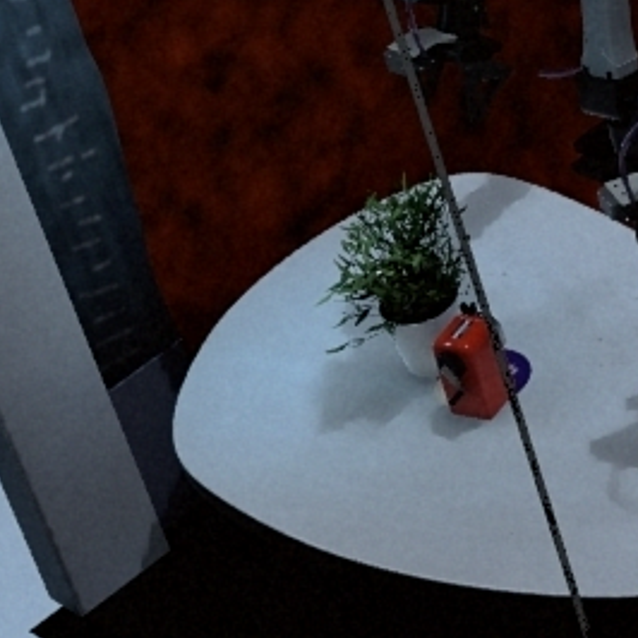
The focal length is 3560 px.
what is distance of the green plant at (420, 320) to the camera
Answer in centimeters. A rough figure will do. Write numbers in words.
Answer:
four hundred forty-seven centimetres
Depth check: is pixel (512, 58) in front of pixel (464, 348) from the camera's point of view? (yes/no)
Answer:
no
How far is pixel (454, 476) from the green plant at (420, 320)? Answer in centimeters. A rough figure will do. Write numbers in words.
Answer:
twenty-four centimetres
From where this photo was taken, how far away is pixel (233, 65)? Answer in centimeters. A rough figure will do. Write numbers in words.
Answer:
four hundred seventy-one centimetres
Please identify which of pixel (356, 521) and pixel (560, 159) is nearest the camera.
Answer:
pixel (356, 521)
Please tell me the depth of pixel (413, 298) as seen from the camera. Answer in centimeters. A rough figure will do. Write numbers in words.
Answer:
four hundred thirty-nine centimetres
Camera-to-pixel (454, 476) range? Answer in centimeters. A rough figure will do. Write numbers in words.
Answer:
four hundred thirty-four centimetres
